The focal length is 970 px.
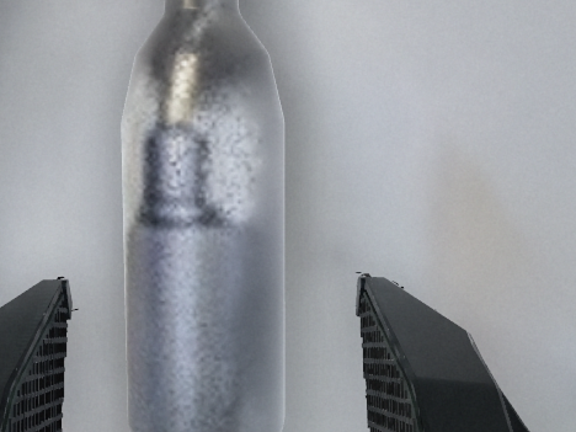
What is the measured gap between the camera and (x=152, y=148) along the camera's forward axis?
10.9 cm

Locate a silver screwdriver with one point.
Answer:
(217, 129)

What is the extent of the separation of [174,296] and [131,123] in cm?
2.1

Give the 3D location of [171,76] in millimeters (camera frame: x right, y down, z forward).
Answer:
(-13, -16, 108)

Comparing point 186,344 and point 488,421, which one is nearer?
point 488,421

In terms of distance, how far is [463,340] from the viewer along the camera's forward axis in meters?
0.093

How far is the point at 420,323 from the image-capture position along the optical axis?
0.097 m

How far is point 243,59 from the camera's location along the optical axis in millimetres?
110

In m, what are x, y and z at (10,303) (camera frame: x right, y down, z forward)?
(-0.029, 0.009, 0.101)

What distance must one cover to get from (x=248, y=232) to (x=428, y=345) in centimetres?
2.8

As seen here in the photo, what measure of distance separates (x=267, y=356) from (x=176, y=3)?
0.043 m

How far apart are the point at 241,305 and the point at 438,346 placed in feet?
0.090

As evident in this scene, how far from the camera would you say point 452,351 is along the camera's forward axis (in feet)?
0.297

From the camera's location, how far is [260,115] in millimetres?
110

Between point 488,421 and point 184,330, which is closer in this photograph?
point 488,421

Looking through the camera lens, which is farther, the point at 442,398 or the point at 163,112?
the point at 163,112

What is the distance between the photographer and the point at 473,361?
3.48 inches

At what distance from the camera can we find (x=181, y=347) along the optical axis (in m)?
0.110
